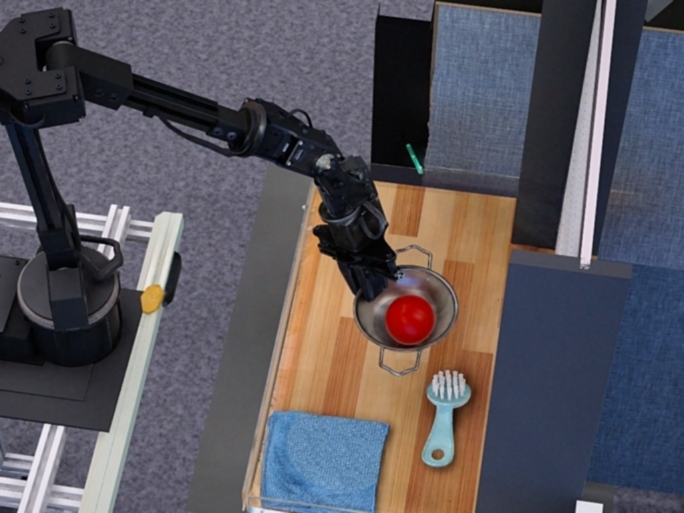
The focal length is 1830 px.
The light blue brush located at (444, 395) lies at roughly 1.71 m from the camera.
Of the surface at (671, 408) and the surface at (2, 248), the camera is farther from the surface at (2, 248).
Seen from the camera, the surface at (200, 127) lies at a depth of 1.53 m.
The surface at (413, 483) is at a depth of 1.67 m.
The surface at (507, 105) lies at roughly 1.80 m from the camera.
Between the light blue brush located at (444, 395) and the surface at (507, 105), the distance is 0.30 m.
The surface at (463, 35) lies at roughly 1.73 m from the camera.
